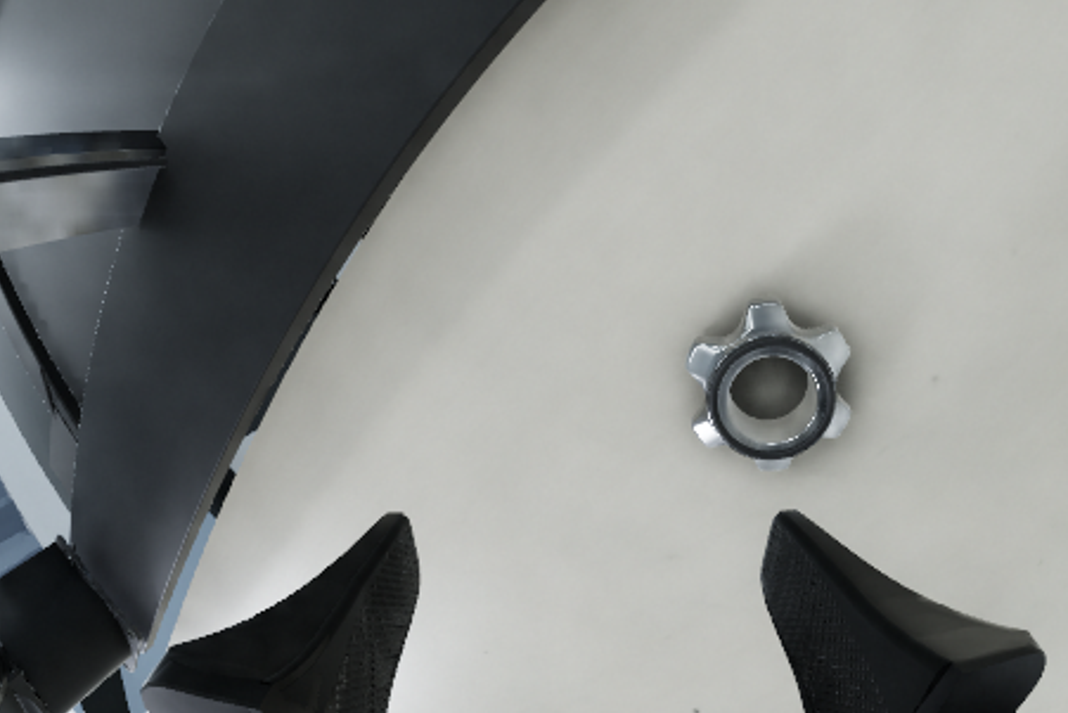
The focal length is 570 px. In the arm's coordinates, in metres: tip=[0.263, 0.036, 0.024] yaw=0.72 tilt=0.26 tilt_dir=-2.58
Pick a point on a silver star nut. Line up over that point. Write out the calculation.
Silver star nut: pixel (713, 356)
Going straight down, the gripper lands at: (634, 446)
Error right in the picture ≈ 0.023 m
Error up in the picture ≈ 0.036 m
Picture right, in the arm's axes = (cos(yaw), sin(yaw)) = (cos(0.72), sin(0.72)) = (0.752, 0.659)
Picture up, in the arm's axes = (-sin(yaw), cos(yaw)) = (-0.659, 0.752)
Move = error right × picture right + error up × picture up = 0.023 × (0.752, 0.659) + 0.036 × (-0.659, 0.752) = (-0.006, 0.042) m
Goal = tip + move = (0.263, 0.036) + (-0.006, 0.042) = (0.257, 0.078) m
Distance to move = √((-0.006)² + 0.042²) = 0.042 m
Lined up to begin with (within 0.02 m)? 0.042 ≥ 0.02, so no
